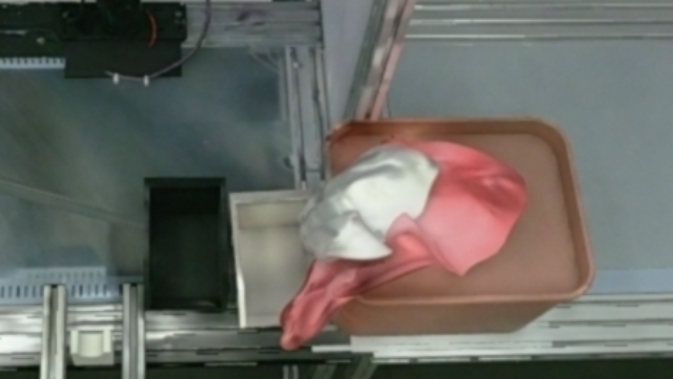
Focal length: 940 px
* **grip width for the black parts bin at (188,206):** 11.4 cm
* **measured depth of the black parts bin at (188,206):** 135.1 cm
* **the black parts bin at (188,206) end-to-end length:** 18.5 cm
* **the pink cloth at (470,216) depth (from camera):** 116.0 cm
